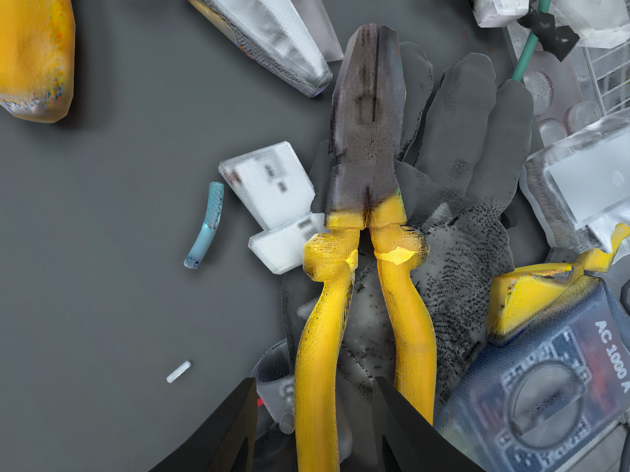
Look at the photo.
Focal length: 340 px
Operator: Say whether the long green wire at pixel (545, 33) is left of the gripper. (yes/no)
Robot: no
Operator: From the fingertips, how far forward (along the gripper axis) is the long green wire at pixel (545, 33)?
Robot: ~109 millimeters
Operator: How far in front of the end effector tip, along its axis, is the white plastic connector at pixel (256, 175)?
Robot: ~57 millimeters
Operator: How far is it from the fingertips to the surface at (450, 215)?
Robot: ~102 millimeters
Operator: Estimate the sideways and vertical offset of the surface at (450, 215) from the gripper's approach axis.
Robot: right 63 millimeters, up 34 millimeters
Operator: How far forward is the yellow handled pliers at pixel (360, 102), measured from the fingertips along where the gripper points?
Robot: ~54 millimeters
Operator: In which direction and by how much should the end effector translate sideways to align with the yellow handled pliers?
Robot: right 17 millimeters
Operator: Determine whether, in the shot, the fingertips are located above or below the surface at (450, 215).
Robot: below
